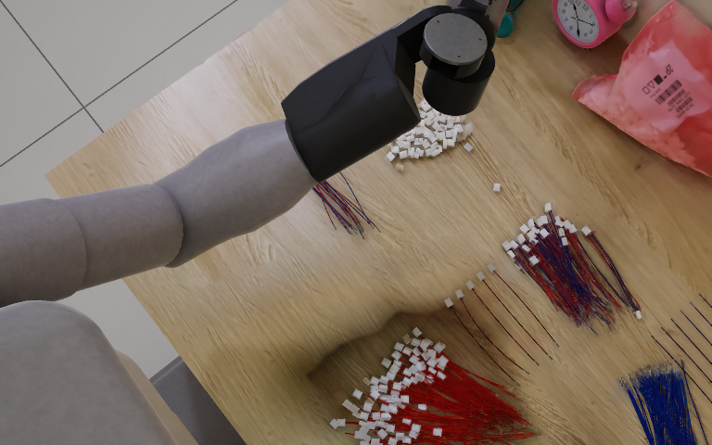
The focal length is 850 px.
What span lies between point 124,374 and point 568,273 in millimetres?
706

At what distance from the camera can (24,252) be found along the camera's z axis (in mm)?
668

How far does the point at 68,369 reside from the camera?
0.40 metres

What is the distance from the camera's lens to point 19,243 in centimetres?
66.7

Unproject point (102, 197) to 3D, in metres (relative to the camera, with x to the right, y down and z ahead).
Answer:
(-0.228, -0.022, 0.769)

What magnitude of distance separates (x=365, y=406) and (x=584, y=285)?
0.30m

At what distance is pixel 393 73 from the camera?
2.595 ft

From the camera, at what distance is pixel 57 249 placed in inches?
27.37

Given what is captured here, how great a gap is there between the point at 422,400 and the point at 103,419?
633 millimetres

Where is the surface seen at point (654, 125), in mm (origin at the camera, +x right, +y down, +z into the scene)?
(360, -117, 1033)

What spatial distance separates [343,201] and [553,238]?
0.26 meters

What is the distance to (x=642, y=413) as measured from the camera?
99.4 cm

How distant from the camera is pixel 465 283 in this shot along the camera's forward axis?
1.03 m

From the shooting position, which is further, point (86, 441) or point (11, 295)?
point (11, 295)

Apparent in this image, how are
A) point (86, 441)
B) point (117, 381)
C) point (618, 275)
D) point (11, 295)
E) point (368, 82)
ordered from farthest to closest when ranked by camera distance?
point (618, 275) > point (368, 82) > point (11, 295) > point (117, 381) > point (86, 441)

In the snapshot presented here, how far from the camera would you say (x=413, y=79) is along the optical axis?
842 mm

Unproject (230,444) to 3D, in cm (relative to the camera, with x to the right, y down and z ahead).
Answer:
(-22.2, 39.2, 151.0)

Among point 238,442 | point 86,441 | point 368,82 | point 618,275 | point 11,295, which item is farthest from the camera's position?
point 238,442

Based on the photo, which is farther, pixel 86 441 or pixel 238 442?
pixel 238 442

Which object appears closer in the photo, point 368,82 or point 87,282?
point 87,282

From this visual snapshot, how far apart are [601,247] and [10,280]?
0.69m

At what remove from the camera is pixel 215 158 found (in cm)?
82.3

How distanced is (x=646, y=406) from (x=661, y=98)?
14.26 inches
